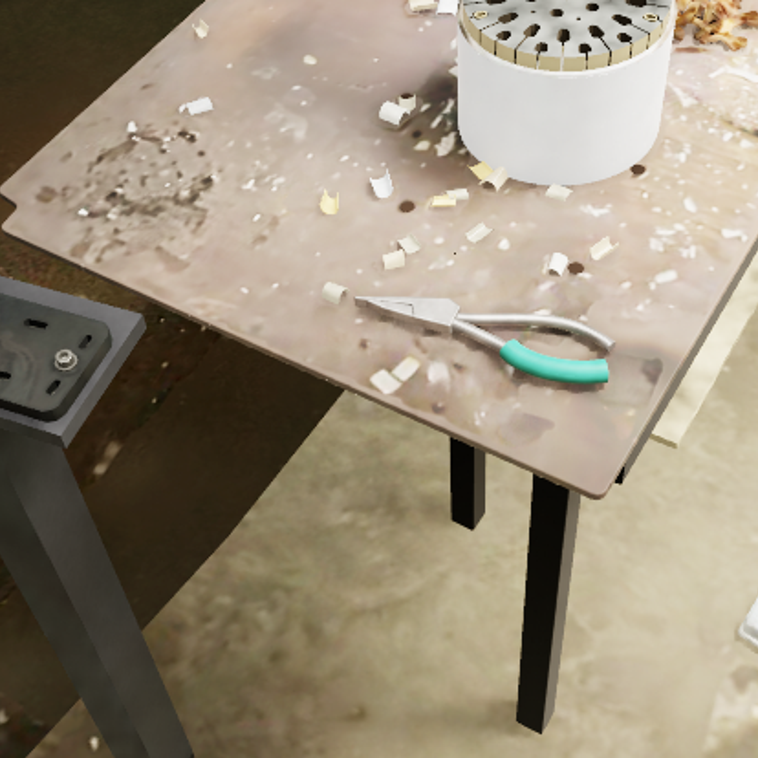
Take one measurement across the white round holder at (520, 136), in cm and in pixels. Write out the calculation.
Real size ≈ 12.6 cm
Edges: (458, 92), (664, 92)
Apparent size = 664 - 458 = 206 px
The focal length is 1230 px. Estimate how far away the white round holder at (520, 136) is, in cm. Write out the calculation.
Distance from the camera = focal length · real size / apparent size = 1230 · 12.6 / 206 = 75.2 cm
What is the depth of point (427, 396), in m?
0.681
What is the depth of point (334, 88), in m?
0.859
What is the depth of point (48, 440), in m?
0.679
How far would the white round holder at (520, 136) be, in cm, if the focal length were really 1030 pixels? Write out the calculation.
Distance from the camera = focal length · real size / apparent size = 1030 · 12.6 / 206 = 63.0 cm
